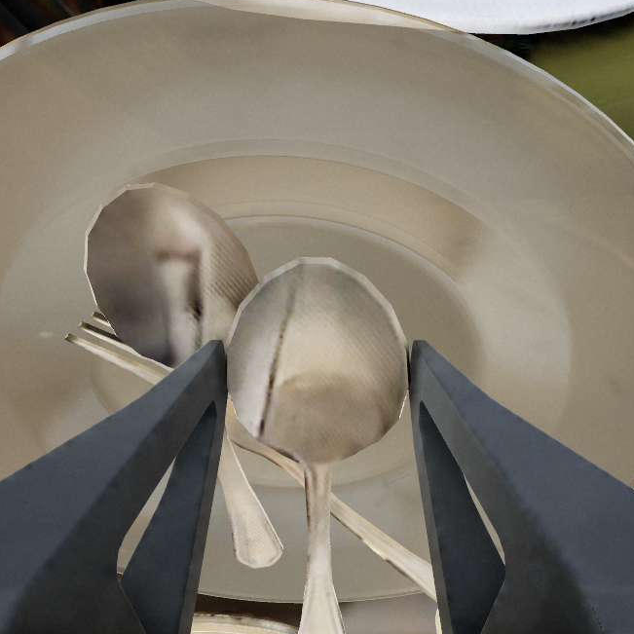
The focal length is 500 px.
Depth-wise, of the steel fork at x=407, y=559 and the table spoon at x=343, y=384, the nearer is the table spoon.
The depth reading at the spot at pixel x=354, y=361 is 5 inches.
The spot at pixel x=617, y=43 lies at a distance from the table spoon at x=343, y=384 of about 6 inches.
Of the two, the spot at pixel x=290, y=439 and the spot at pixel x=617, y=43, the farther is the spot at pixel x=617, y=43.
